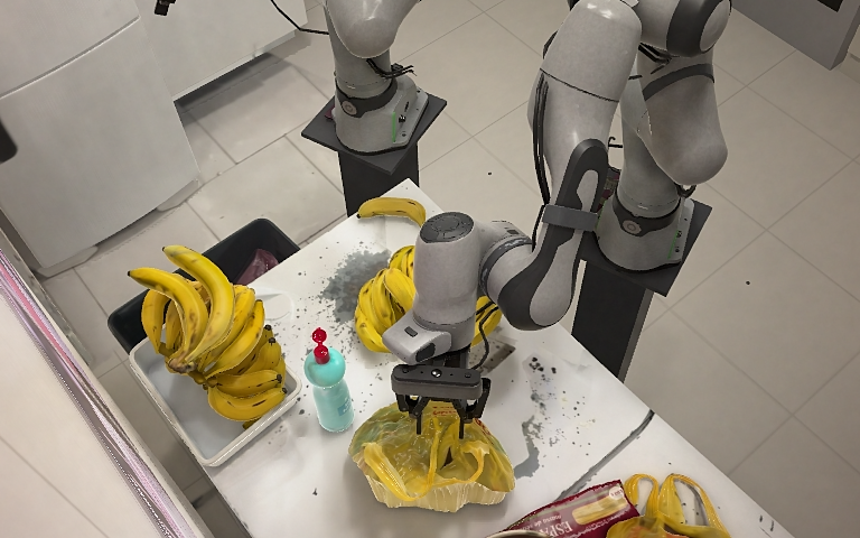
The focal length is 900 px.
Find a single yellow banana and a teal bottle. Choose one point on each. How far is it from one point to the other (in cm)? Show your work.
Single yellow banana: at (394, 209), depth ≈ 178.3 cm
Teal bottle: at (332, 383), depth ≈ 139.7 cm
Offset in the image plane ≈ 30.9 cm
Depth offset = 178.3 - 139.7 = 38.6 cm
Straight-line distance = sqrt(offset in the image plane^2 + depth offset^2) = sqrt(30.9^2 + 38.6^2) = 49.4 cm
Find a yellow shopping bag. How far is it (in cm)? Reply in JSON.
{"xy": [657, 507], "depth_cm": 144.6}
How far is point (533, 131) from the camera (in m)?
1.115
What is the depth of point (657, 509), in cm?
143.9
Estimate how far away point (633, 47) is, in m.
1.094
